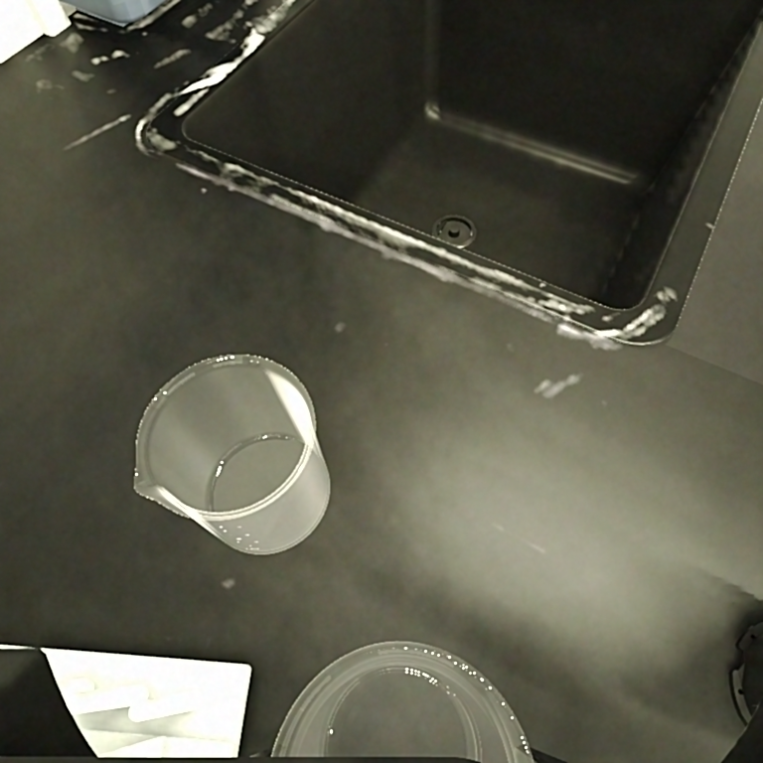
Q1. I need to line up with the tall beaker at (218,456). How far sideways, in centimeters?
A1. left 10.0

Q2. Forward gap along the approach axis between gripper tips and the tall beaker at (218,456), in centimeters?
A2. 18.4

